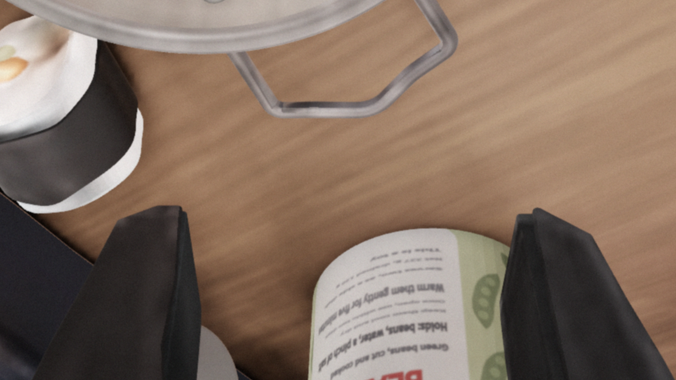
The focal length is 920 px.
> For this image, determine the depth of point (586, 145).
21.4 centimeters
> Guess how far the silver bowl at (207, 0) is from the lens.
15.1 centimeters
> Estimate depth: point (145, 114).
21.1 centimeters
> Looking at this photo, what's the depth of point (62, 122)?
17.4 centimeters
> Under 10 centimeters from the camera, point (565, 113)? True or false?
false
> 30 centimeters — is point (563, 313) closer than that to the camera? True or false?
true
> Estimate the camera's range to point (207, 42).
14.9 centimeters
